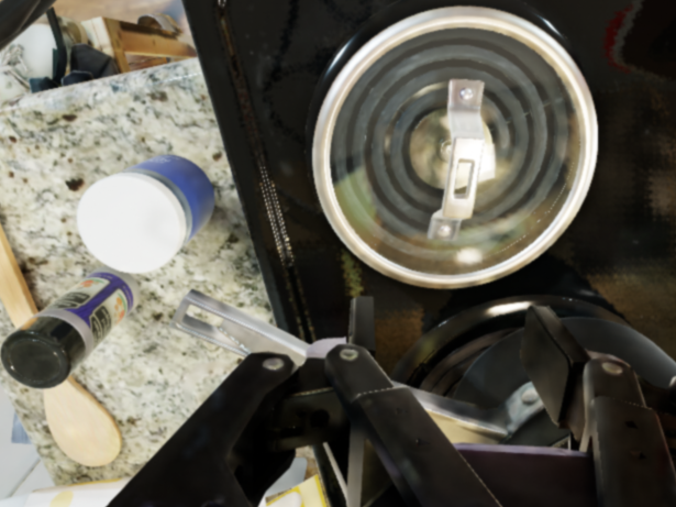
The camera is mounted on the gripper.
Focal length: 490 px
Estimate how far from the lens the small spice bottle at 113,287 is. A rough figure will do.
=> 15 inches, roughly.
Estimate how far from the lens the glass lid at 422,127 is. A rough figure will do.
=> 11 inches, roughly.
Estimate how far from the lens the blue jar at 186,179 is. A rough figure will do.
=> 14 inches, roughly.
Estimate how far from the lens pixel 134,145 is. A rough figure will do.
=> 15 inches, roughly.
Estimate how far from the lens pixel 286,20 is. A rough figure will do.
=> 12 inches, roughly.
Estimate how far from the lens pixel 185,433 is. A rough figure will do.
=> 4 inches, roughly.
